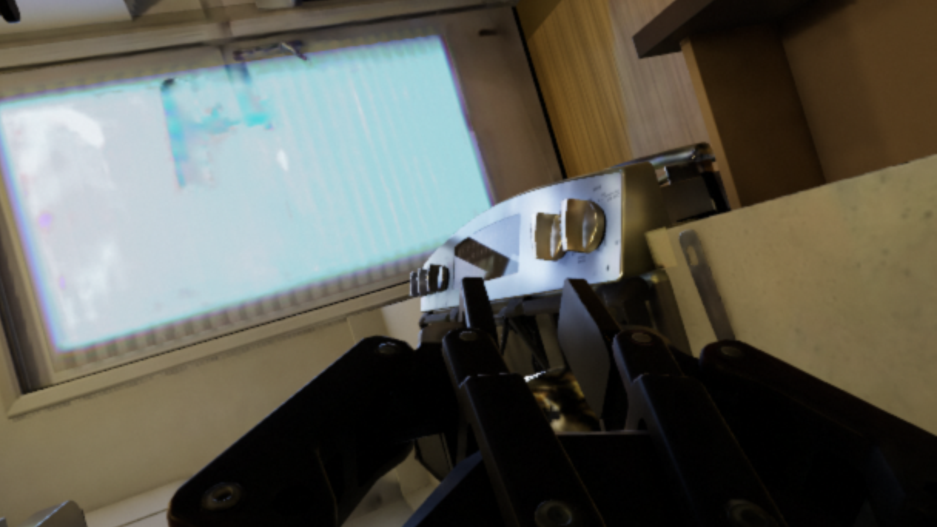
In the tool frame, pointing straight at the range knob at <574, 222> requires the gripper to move down.
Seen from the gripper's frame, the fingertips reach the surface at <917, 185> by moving 237 mm to the right, 7 mm up and 127 mm forward.
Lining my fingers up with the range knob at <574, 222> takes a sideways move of 118 mm to the right.
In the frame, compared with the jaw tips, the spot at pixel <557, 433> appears lower.
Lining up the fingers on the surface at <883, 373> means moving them 254 mm to the right and 111 mm down.
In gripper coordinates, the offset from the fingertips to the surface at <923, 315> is 252 mm to the right, 64 mm down and 113 mm forward.
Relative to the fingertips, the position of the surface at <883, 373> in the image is lower.
